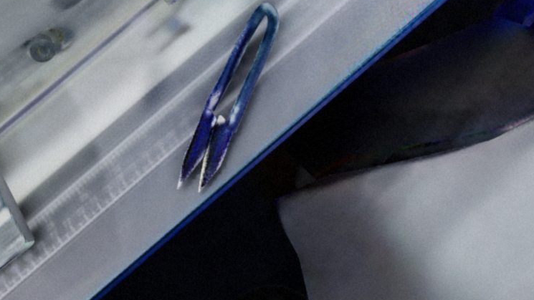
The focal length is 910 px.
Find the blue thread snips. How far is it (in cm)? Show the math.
Pixel: (222, 83)
Endpoints: (211, 90), (246, 105)
Size in the image = √((246 - 211)² + (105 - 90)²) = 38 px
Actual size ≈ 2.4 cm
Distance from the camera = focal length × actual size / size in the image = 910 × 2.4 / 38 = 57.5 cm
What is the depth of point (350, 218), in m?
0.734
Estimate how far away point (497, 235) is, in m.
0.685
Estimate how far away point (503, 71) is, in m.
0.728
